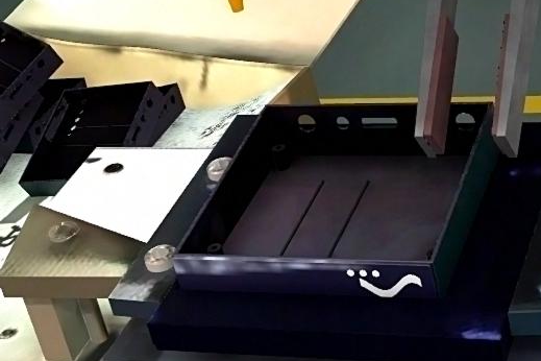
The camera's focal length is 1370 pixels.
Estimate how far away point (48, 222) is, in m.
0.592
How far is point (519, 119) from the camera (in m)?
0.544
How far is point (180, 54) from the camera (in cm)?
137.5
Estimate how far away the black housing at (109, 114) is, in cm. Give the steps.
True span ≈ 13.3 cm
Edges: (30, 158), (158, 89)
Span in pixels = √((158 − 30)² + (158 − 89)²) = 145 px
Depth = focal length × true span / span in pixels = 1370 × 13.3 / 145 = 125.7 cm
